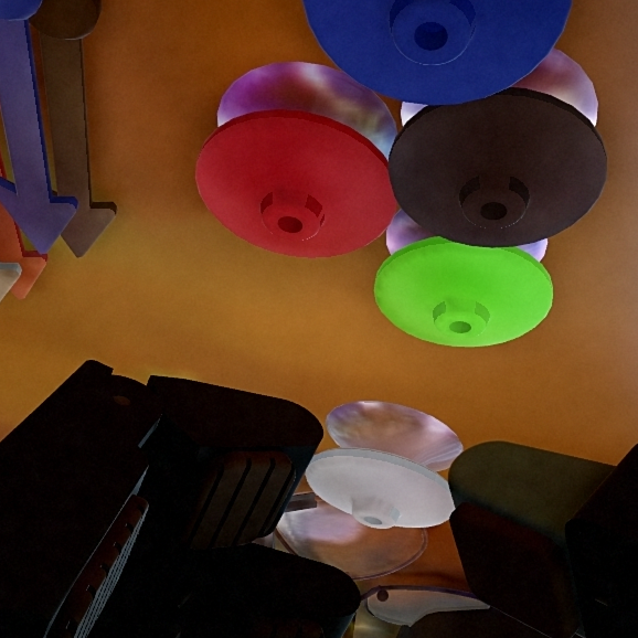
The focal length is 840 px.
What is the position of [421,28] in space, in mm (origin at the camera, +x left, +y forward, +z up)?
(-9, 77, 26)

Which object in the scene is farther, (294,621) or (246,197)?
(294,621)

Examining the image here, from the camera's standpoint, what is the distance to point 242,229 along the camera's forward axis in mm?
107

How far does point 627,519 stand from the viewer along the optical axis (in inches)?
3.86

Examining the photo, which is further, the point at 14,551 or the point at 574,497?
the point at 574,497

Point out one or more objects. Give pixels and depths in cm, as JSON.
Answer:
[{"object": "white plastic disc", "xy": [397, 442], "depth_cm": 12.9}, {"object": "dark brown plastic disc", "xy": [466, 181], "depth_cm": 9.2}, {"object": "red plastic disc", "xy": [283, 169], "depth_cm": 9.6}]

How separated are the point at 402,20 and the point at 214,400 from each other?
0.067 m

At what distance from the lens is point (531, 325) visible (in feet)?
0.383

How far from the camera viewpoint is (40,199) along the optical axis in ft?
0.387

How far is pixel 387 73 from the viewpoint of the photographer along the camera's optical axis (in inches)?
3.25

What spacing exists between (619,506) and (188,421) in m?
0.058

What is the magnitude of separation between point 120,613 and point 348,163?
69 millimetres

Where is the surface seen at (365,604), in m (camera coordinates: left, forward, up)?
(-0.016, 0.280, -0.097)

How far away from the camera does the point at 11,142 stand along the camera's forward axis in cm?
10.9

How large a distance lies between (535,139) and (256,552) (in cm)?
8.2

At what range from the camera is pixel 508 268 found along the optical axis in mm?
107

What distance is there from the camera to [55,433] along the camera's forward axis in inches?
4.04

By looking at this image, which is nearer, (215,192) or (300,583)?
(215,192)
